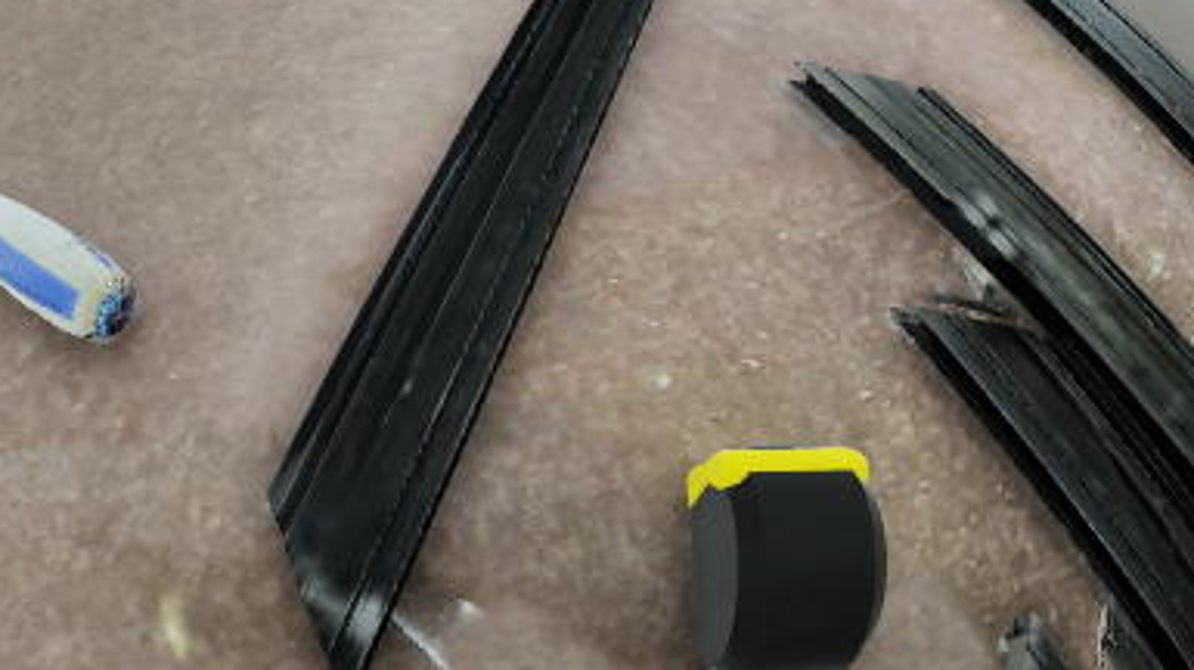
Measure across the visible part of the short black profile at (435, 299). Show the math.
Real size ≈ 4.6 cm
Opposite edges: (378, 275), (514, 334)
Apparent size = √((514 - 378)² + (334 - 275)²) = 148 px
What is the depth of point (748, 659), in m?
0.168
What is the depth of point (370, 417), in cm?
23.2
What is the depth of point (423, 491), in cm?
22.0
